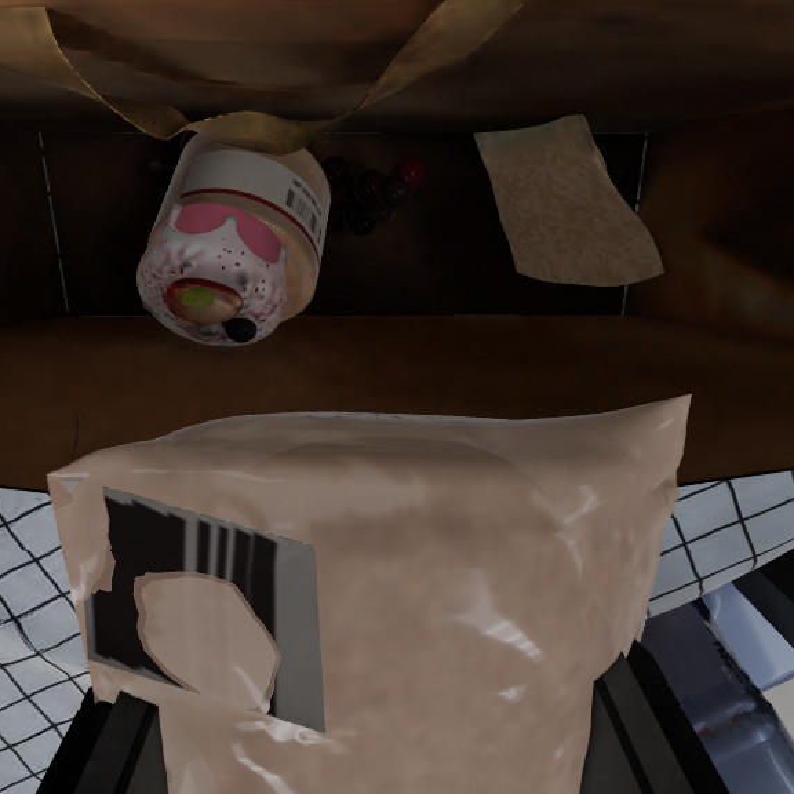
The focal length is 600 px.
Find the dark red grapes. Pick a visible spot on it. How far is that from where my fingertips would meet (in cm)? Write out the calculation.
Where the fingertips would meet: pixel (377, 640), depth: about 11.3 cm
Dark red grapes: pixel (361, 210), depth: about 35.9 cm
Forward = object depth - fingertip depth = 35.9 - 11.3 = 24.6 cm
Right of the fingertips: about -0.4 cm
Down from the fingertips: about -15.7 cm
Total distance = sqrt(forward^2 + right^2 + down^2) = sqrt(24.6^2 + (-0.4)^2 + (-15.7)^2) = 29.2 cm
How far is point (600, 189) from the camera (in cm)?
32.9
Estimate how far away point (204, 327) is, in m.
0.269
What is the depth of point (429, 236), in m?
0.410
